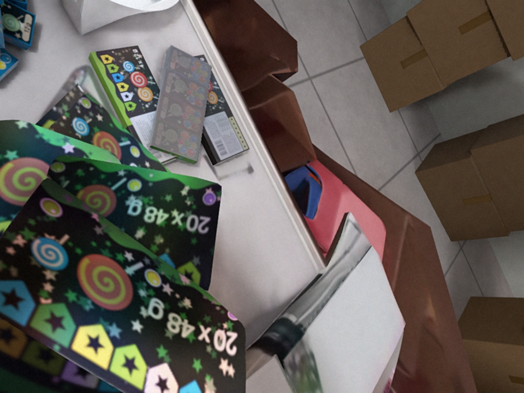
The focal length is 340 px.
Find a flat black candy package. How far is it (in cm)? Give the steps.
Pixel: (121, 82)
Edge pixels: (116, 114), (159, 92)
Size in the image = sqrt((159 - 116)^2 + (114 - 92)^2) = 48 px
Actual size ≈ 8.0 cm
Distance from the camera = focal length * actual size / size in the image = 340 * 8.0 / 48 = 56.7 cm
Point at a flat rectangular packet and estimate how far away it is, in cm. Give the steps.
Pixel: (193, 84)
Edge pixels: (158, 100), (205, 109)
Size in the image = sqrt((205 - 158)^2 + (109 - 100)^2) = 48 px
Actual size ≈ 8.3 cm
Distance from the camera = focal length * actual size / size in the image = 340 * 8.3 / 48 = 58.8 cm
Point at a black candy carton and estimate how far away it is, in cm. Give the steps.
Pixel: (106, 280)
Edge pixels: (83, 368), (162, 259)
Size in the image = sqrt((162 - 83)^2 + (368 - 259)^2) = 135 px
Actual size ≈ 11.4 cm
Distance from the camera = focal length * actual size / size in the image = 340 * 11.4 / 135 = 28.7 cm
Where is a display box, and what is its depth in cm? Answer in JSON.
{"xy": [171, 202], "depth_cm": 35.9}
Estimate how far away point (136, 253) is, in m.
0.315
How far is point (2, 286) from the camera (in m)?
0.224
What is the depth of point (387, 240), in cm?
136.1
